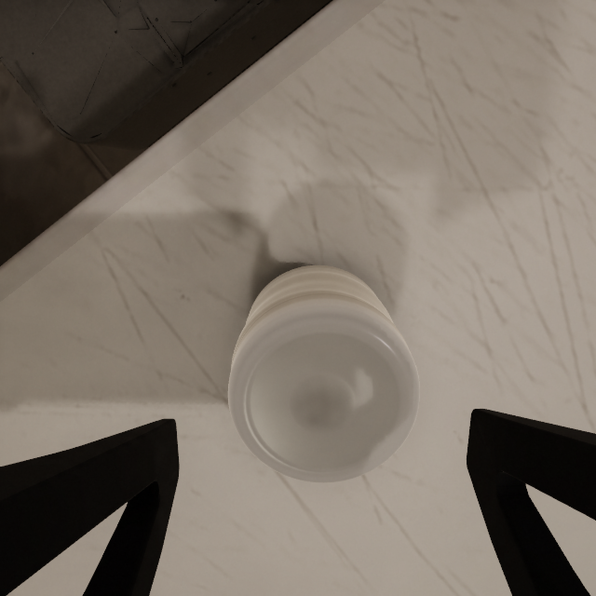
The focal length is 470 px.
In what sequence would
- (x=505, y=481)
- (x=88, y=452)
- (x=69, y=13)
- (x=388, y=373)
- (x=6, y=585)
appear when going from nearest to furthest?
(x=6, y=585) < (x=88, y=452) < (x=505, y=481) < (x=388, y=373) < (x=69, y=13)

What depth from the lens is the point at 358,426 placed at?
0.12m

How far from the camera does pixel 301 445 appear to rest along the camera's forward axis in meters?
0.13

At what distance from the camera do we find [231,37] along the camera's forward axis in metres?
0.61

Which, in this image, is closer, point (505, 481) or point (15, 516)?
point (15, 516)

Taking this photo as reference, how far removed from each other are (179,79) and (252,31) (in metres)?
0.12

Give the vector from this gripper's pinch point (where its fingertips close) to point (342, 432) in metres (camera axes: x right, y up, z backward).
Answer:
(0.007, -0.004, -0.022)

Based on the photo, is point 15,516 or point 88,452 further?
point 88,452

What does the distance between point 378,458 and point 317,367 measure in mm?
32

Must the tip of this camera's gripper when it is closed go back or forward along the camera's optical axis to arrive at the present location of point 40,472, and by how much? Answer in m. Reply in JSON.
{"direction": "back", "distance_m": 0.047}

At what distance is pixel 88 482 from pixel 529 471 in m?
0.07

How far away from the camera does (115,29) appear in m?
0.59

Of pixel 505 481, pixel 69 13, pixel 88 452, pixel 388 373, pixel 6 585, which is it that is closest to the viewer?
pixel 6 585

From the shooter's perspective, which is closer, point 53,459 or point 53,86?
point 53,459

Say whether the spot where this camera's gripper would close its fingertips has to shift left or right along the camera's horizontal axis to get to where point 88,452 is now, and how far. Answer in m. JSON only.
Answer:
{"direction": "left", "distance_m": 0.036}

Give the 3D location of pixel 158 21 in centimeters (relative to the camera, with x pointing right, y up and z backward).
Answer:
(-17.7, 35.1, -59.3)

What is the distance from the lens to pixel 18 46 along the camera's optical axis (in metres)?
0.60

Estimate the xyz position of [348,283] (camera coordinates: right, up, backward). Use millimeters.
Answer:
(16, 5, -149)

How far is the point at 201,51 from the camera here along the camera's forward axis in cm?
60.1

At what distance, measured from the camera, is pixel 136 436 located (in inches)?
3.16

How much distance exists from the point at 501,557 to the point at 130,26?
0.69 m

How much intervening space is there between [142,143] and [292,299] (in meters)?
0.74

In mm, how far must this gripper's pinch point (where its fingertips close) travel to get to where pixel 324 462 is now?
28

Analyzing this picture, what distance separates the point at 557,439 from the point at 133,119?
2.242 ft

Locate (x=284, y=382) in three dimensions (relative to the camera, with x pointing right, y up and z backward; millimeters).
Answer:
(-4, -22, -122)

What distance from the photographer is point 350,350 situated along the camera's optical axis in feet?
0.39

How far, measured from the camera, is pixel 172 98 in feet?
2.19
